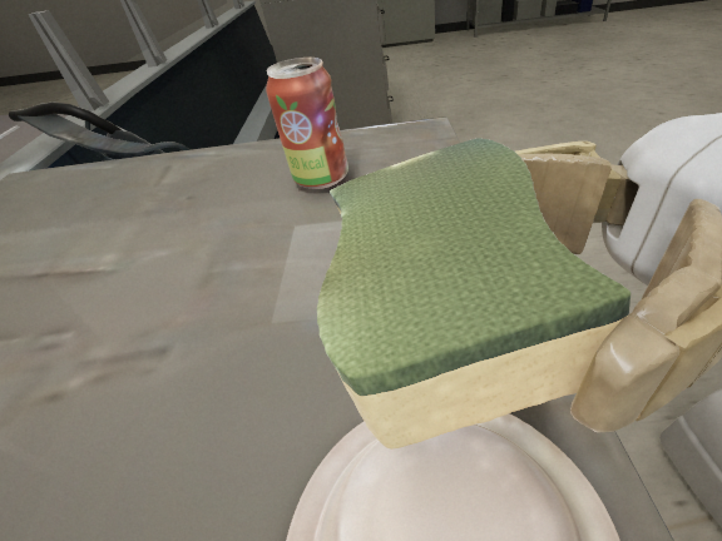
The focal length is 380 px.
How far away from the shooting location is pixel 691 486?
32.45 inches

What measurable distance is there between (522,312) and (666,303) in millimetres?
35

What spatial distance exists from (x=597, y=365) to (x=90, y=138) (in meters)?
0.918

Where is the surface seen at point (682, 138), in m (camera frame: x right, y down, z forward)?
(0.132, -0.054, 0.143)

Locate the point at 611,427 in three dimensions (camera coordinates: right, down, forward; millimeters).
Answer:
(62, 39, 88)

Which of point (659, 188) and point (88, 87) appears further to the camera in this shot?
point (88, 87)

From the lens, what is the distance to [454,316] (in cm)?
9.5

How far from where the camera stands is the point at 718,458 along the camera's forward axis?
74.0 centimetres

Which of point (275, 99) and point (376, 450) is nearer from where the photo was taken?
point (376, 450)

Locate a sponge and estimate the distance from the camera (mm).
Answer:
(471, 338), 88 mm

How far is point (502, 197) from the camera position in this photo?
124mm

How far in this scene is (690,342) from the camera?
0.078 meters

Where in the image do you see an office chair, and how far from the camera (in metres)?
(55, 124), 0.863 metres

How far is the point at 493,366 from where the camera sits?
0.091 meters

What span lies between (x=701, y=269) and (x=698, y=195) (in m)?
0.058

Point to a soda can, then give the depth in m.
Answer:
[308,90], 0.363 m

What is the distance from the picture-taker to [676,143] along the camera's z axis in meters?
0.143

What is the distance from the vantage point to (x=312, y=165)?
40.9 cm

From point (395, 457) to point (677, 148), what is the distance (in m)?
0.172

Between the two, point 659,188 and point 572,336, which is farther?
point 659,188
